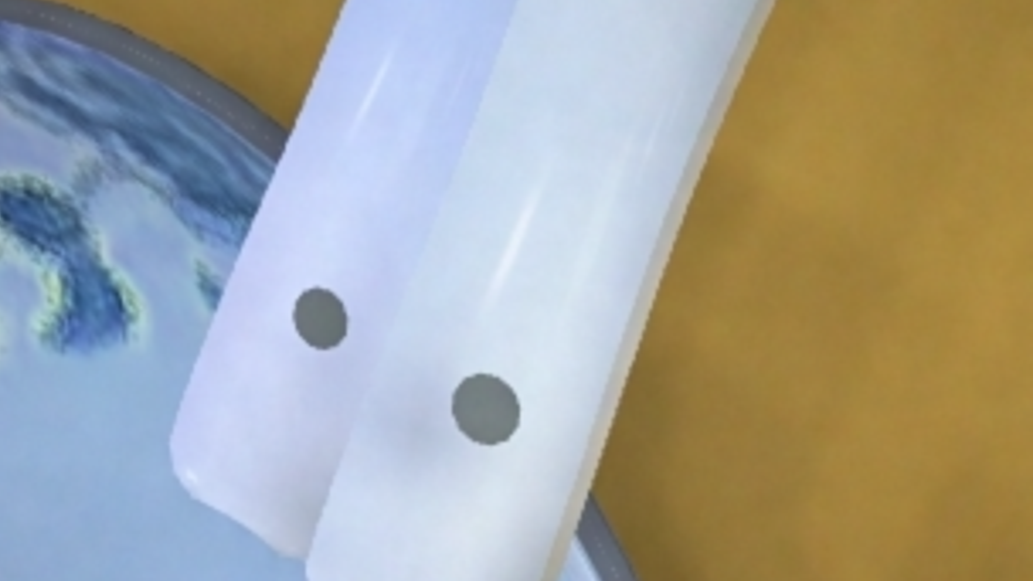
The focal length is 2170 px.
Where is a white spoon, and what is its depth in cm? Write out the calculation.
Position in the image: (470, 426)
Edge pixels: (469, 138), (681, 223)
Size in the image = sqrt((681 - 469)**2 + (223 - 138)**2) = 228 px
Real size ~ 1.3 cm
Depth = focal length * real size / size in the image = 2170 * 1.3 / 228 = 12.4 cm
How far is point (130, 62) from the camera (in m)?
0.178
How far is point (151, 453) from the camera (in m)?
0.227
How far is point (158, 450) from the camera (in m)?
0.226
